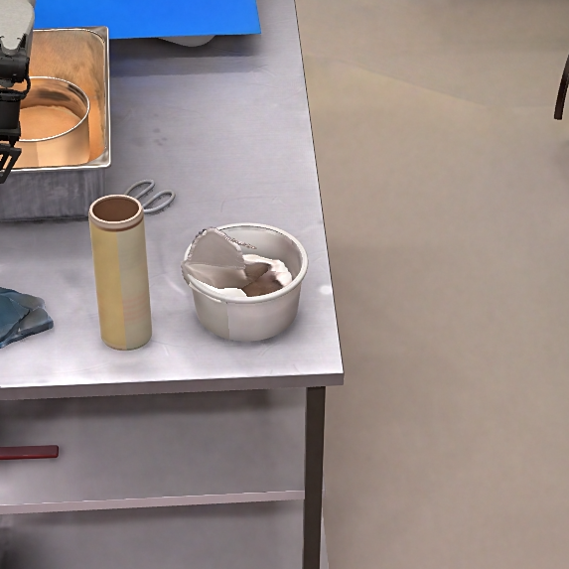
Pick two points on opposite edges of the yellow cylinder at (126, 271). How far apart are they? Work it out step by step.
True size ≈ 9.8 cm
Edges: (94, 274), (147, 270)
Size in the image = √((147 − 94)² + (274 − 270)²) = 53 px
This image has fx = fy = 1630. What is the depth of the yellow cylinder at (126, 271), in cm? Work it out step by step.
Depth = focal length × true size ÷ size in the image = 1630 × 9.8 ÷ 53 = 301.4 cm
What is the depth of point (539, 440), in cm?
409.1
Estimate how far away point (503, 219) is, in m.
4.73
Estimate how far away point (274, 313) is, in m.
3.07
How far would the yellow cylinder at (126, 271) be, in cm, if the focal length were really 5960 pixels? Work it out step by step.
Depth = focal length × true size ÷ size in the image = 5960 × 9.8 ÷ 53 = 1102.0 cm
